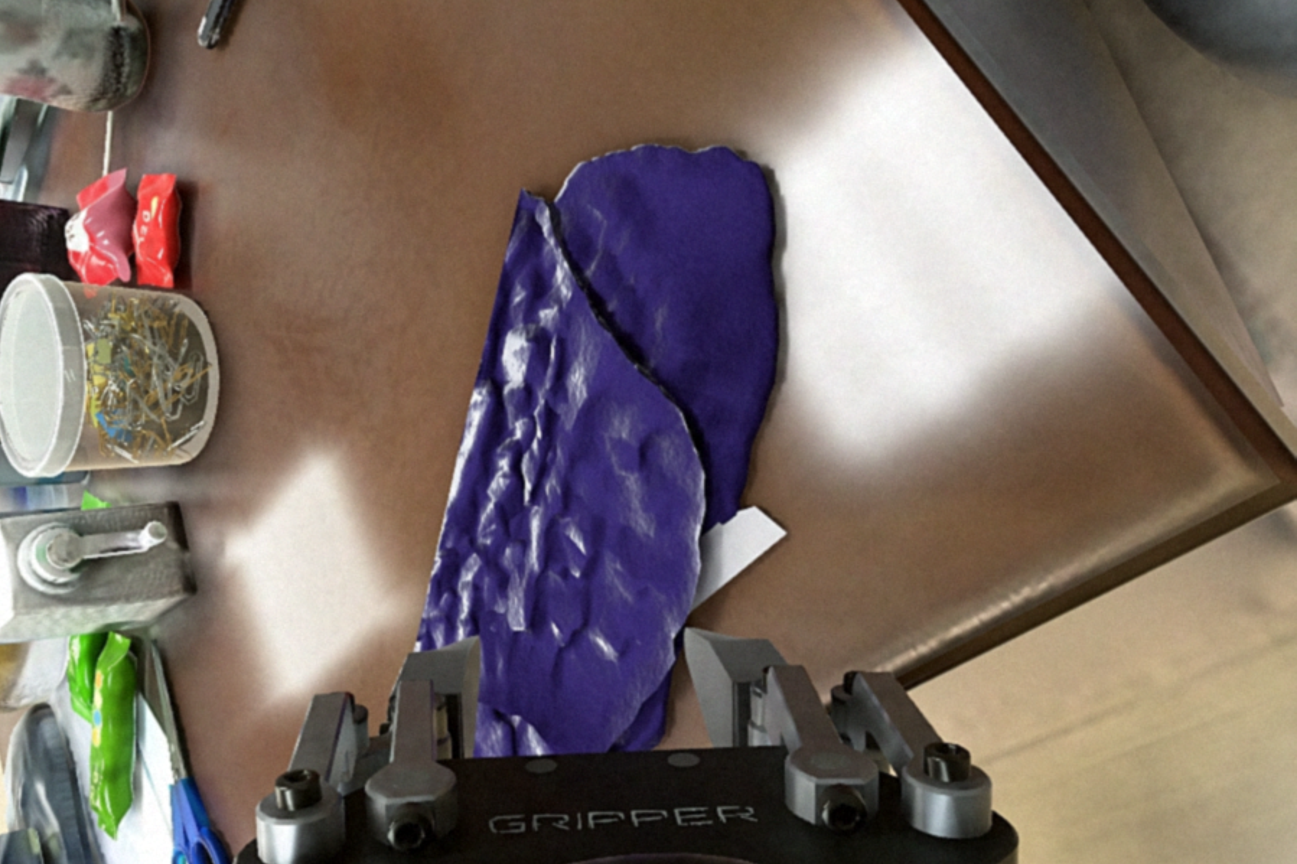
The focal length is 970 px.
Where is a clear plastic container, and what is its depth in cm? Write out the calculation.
Position in the image: (26, 323)
Edges: (38, 274), (38, 477)
Size in pixels = 477 - 274 = 203 px
Real size ≈ 9.5 cm
Distance = focal length · real size / size in pixels = 970 · 9.5 / 203 = 45.4 cm
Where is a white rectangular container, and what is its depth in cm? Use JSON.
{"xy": [23, 597], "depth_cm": 46.2}
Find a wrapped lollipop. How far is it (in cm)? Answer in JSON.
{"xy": [110, 244], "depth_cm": 52.8}
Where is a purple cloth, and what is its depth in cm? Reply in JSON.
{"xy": [647, 325], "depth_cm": 29.9}
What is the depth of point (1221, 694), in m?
0.841
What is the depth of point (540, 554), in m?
0.329
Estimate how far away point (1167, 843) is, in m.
0.873
